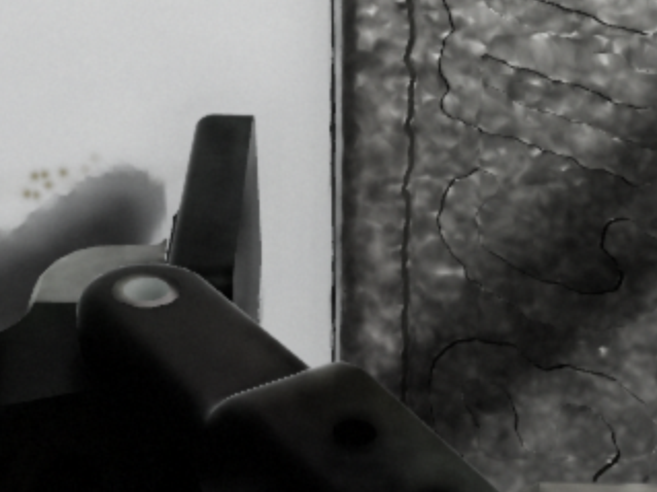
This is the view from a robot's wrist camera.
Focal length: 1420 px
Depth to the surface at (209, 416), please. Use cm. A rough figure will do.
10 cm.

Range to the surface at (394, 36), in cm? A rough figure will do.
15 cm.

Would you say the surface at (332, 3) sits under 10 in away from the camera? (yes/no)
Yes.

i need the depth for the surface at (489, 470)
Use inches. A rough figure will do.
6 in.

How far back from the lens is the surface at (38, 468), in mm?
116 mm.

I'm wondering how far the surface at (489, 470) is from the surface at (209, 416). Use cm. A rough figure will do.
7 cm.

